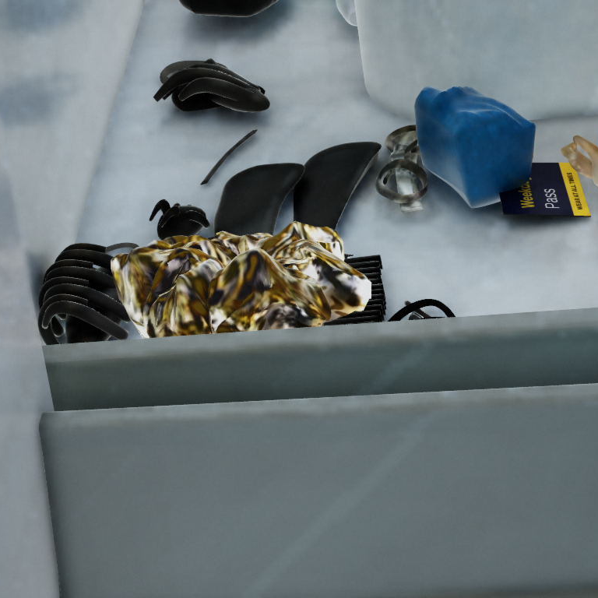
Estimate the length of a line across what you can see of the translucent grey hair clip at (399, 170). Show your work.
True size ~ 2.0 cm
Edges: (376, 176), (419, 166)
Size in pixels = sqrt((419 - 376)**2 + (176 - 166)**2) = 44 px
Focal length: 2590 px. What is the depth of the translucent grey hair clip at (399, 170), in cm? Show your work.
Distance = focal length * true size / size in pixels = 2590 * 2.0 / 44 = 117.7 cm
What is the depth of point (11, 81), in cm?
109.3
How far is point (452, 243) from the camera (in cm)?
114.8
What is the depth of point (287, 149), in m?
1.246
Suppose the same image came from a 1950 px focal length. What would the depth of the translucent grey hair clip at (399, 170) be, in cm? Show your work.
Distance = focal length * true size / size in pixels = 1950 * 2.0 / 44 = 88.6 cm
